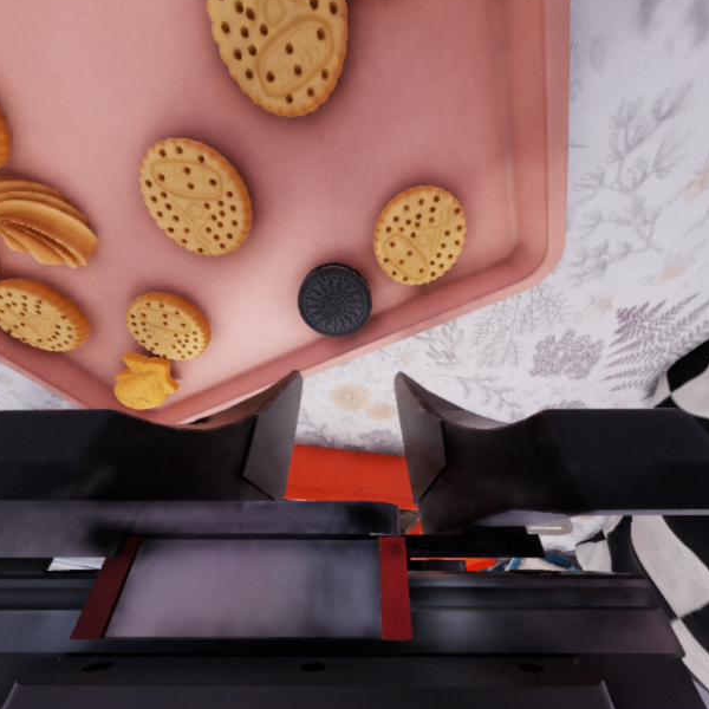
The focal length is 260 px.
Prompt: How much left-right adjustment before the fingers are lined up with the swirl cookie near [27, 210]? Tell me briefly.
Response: Probably 156 mm to the left.

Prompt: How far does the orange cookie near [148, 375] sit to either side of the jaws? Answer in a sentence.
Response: That's 147 mm to the left.

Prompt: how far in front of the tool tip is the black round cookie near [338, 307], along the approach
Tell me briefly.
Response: The black round cookie near [338, 307]: 39 mm.

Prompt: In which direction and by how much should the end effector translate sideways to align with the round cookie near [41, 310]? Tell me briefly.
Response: For the round cookie near [41, 310]: 190 mm to the left.

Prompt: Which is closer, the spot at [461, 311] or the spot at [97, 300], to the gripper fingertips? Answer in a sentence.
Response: The spot at [461, 311] is closer.

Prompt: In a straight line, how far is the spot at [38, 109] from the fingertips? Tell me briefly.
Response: 179 mm in a straight line.

